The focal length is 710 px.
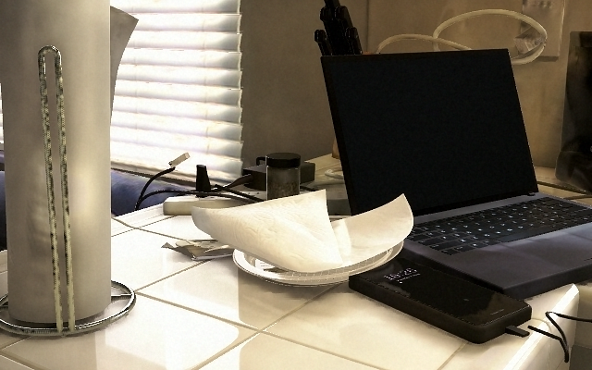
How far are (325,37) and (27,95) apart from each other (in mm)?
735

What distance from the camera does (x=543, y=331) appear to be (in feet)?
1.936

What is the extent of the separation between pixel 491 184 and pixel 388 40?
0.403 metres

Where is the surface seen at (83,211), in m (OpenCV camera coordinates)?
(-0.179, 0.022, 0.600)

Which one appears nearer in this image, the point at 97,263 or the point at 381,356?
the point at 381,356

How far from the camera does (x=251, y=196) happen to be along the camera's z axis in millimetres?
944

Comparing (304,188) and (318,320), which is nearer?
(318,320)

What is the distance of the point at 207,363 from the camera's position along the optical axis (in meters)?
0.560

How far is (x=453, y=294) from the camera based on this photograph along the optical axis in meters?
0.657

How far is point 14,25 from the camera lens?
21.91 inches

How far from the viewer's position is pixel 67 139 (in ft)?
1.894

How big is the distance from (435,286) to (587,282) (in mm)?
182

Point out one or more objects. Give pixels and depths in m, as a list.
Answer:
- cutlery packet (197, 253): 0.784 m
- kitchen knife (320, 39): 1.222 m
- metal paper towel holder (109, 320): 0.619 m
- folded white paper towel (279, 241): 0.719 m

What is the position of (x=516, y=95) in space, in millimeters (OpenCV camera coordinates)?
(316, -128, 1022)

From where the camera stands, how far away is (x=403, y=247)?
2.557 ft

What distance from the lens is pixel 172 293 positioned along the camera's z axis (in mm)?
696

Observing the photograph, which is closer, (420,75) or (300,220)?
(300,220)

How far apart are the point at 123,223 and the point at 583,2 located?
84.7 cm
